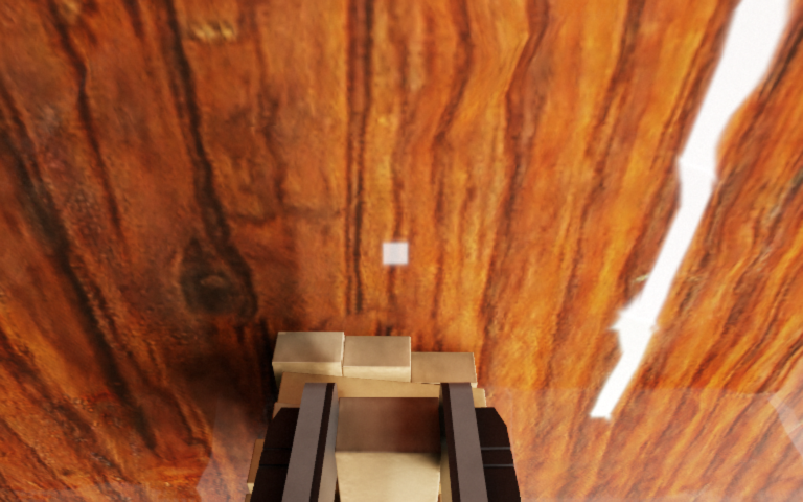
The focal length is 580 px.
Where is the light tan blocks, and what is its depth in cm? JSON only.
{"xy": [393, 359], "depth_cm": 20.9}
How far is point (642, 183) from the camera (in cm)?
17.2
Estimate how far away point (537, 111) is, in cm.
15.5
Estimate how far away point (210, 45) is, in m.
0.142
